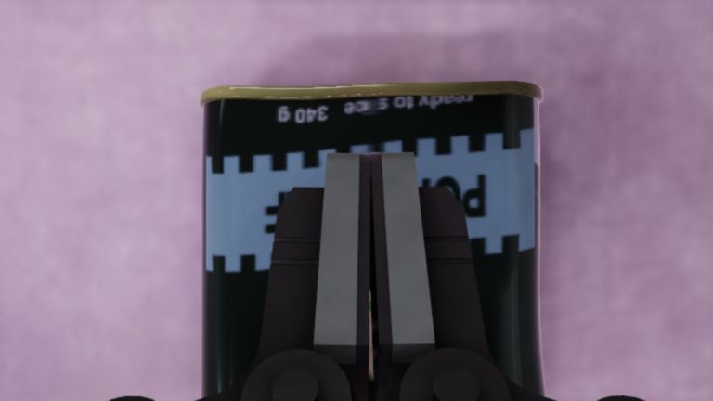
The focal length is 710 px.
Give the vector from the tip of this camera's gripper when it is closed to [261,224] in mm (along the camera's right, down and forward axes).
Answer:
(-26, 2, 66)

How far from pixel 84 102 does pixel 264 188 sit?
0.084 m

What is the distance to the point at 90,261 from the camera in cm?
22.6

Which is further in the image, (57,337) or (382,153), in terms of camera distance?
(57,337)

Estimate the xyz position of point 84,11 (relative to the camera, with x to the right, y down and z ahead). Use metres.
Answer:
(-0.086, -0.060, 0.227)

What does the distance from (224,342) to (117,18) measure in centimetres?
11.4

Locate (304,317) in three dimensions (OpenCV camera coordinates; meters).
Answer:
(-0.007, 0.015, 0.091)

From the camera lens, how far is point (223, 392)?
0.275 ft

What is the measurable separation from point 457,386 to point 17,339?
19.2cm

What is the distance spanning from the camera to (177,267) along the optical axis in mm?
226

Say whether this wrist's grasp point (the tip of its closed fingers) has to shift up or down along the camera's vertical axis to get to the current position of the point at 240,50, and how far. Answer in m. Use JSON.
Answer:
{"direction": "up", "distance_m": 0.051}

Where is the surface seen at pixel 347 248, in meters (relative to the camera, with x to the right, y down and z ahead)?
(-0.001, 0.006, 0.095)

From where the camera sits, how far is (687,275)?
0.225 metres

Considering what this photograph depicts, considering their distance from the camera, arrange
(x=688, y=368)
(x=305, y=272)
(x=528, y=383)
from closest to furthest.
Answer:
1. (x=305, y=272)
2. (x=528, y=383)
3. (x=688, y=368)

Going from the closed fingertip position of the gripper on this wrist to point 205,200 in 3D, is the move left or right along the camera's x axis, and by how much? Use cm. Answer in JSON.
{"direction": "left", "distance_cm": 4.1}

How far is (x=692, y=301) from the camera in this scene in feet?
0.737

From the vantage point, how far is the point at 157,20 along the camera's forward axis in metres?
0.227

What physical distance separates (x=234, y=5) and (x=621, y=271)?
0.488 feet

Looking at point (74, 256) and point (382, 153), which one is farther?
point (74, 256)

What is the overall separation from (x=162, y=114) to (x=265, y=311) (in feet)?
0.489

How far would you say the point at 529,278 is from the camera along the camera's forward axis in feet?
0.591

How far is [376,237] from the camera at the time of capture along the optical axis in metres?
0.096

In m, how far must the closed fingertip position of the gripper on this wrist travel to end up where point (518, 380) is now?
0.085

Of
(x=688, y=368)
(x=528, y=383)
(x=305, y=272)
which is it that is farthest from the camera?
(x=688, y=368)

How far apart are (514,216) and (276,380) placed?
0.113 metres

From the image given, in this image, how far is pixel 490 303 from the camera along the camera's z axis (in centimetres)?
17.7

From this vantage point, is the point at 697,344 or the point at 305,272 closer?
the point at 305,272
